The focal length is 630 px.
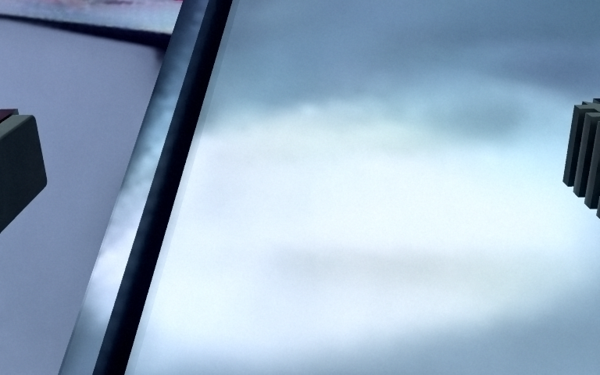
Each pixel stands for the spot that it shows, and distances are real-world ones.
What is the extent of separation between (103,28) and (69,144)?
74 millimetres

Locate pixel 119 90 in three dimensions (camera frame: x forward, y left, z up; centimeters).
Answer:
(33.6, 9.6, 5.2)

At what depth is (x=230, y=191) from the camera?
200 millimetres

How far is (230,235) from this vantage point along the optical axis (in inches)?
7.64

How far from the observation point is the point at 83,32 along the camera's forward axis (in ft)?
1.143

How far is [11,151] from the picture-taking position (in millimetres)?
86

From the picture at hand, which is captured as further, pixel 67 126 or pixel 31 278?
pixel 67 126

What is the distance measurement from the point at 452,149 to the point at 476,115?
18mm

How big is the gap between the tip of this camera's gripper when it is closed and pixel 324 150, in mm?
115

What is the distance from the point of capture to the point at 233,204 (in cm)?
19.8

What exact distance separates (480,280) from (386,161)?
4.9 centimetres

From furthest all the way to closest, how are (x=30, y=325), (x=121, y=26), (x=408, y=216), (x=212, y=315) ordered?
(x=121, y=26) > (x=30, y=325) > (x=408, y=216) > (x=212, y=315)

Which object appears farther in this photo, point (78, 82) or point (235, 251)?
point (78, 82)

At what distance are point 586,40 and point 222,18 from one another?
0.144 meters

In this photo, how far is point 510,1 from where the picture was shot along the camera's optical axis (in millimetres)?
248

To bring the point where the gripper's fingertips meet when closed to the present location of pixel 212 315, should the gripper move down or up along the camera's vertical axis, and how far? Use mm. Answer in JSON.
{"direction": "down", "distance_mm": 43}

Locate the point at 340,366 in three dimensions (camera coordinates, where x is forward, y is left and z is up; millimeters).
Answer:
(181, -12, -51)

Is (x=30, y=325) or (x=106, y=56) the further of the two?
(x=106, y=56)

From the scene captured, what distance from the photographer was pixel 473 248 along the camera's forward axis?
201 millimetres

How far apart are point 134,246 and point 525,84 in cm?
14.9

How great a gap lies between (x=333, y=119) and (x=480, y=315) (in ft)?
0.261

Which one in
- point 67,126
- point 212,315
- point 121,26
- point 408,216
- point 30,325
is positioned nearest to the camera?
point 212,315

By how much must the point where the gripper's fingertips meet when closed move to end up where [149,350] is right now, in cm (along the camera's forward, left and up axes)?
(8.1, 4.3, -5.2)

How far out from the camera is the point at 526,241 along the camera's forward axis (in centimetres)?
20.4

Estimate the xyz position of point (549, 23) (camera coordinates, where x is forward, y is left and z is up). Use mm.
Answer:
(245, -97, 63)

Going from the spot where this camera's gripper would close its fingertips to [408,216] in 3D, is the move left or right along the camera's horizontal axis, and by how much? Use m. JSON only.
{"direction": "right", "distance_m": 0.034}

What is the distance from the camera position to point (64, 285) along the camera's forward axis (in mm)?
289
